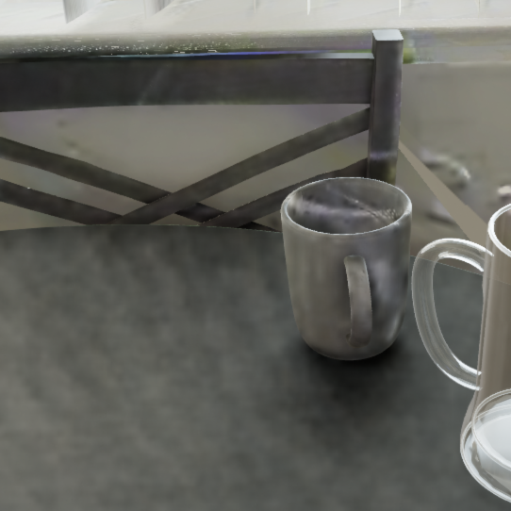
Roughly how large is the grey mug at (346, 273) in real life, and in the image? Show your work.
Physical span ≈ 12.9 cm
Endpoints: (346, 177), (346, 360)
Span in pixels = 360 - 177 = 183 px
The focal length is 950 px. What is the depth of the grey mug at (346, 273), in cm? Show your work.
Depth = focal length * physical span / span in pixels = 950 * 12.9 / 183 = 67.0 cm
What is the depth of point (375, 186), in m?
0.67
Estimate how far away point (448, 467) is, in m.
0.57
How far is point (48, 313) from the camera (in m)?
0.72
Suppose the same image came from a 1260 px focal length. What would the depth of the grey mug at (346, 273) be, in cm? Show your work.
Depth = focal length * physical span / span in pixels = 1260 * 12.9 / 183 = 88.8 cm
